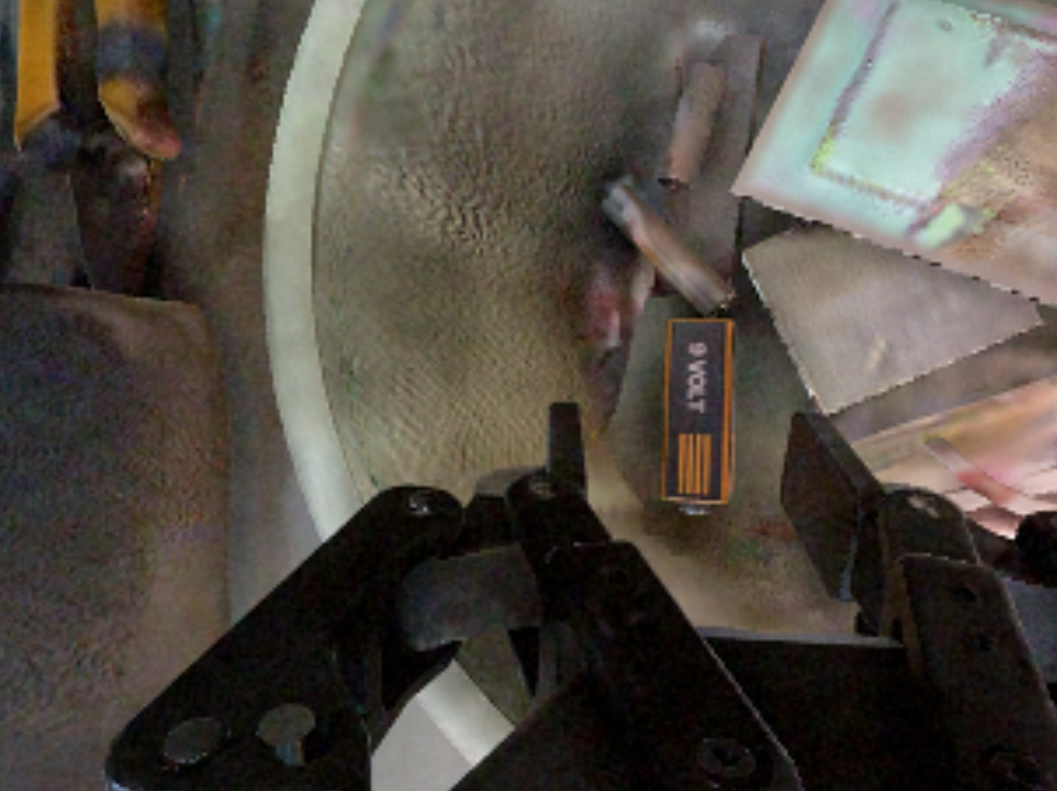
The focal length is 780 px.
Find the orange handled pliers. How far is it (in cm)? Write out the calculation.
Pixel: (68, 19)
Edges: (18, 107), (167, 94)
Apparent size = √((167 − 18)² + (107 − 94)²) = 150 px
Real size ≈ 4.9 cm
Distance = focal length × real size ÷ apparent size = 780 × 4.9 ÷ 150 = 25.5 cm
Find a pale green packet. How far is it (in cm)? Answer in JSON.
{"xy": [995, 187], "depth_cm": 17.6}
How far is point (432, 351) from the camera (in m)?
0.175
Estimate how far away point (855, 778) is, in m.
0.074
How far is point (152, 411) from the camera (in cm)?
23.0
